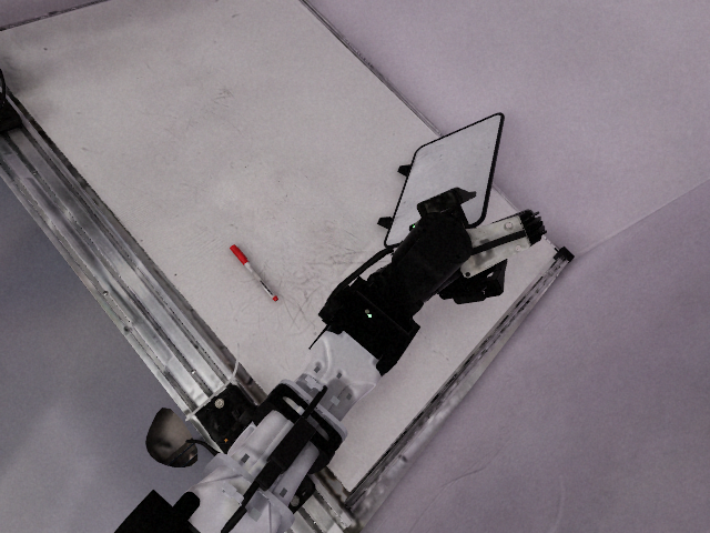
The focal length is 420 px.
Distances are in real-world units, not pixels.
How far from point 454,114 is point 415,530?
0.873 meters

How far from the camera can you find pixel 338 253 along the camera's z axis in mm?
834

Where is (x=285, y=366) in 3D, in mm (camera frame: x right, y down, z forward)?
(-118, 171, 719)

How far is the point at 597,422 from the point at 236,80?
92.8 centimetres

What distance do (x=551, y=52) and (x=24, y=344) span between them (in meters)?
1.015

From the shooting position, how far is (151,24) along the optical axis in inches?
37.27

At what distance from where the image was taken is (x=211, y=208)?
80.3 cm

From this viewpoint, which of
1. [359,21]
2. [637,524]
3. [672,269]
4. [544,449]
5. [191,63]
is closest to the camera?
[637,524]

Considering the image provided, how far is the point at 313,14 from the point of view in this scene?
113.8 cm

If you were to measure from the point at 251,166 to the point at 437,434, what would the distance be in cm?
63.4

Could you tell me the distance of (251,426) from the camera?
0.482 meters

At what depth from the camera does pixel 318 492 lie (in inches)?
25.34

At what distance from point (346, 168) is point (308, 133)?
11.6 centimetres

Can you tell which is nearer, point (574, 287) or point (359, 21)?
point (574, 287)

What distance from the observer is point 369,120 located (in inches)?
39.39

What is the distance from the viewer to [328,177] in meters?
0.903

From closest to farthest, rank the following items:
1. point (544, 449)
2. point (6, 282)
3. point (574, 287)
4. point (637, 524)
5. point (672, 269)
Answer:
point (637, 524) → point (544, 449) → point (672, 269) → point (6, 282) → point (574, 287)

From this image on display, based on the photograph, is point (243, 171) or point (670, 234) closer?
point (670, 234)

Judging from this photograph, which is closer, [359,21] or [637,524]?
[637,524]

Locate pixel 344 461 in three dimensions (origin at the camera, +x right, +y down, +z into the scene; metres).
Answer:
(-0.017, 0.315, 0.682)

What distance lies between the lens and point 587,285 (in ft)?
2.532

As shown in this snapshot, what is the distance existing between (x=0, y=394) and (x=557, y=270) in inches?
41.03

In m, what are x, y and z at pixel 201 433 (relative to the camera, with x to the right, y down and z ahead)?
(-0.231, 0.251, 0.634)
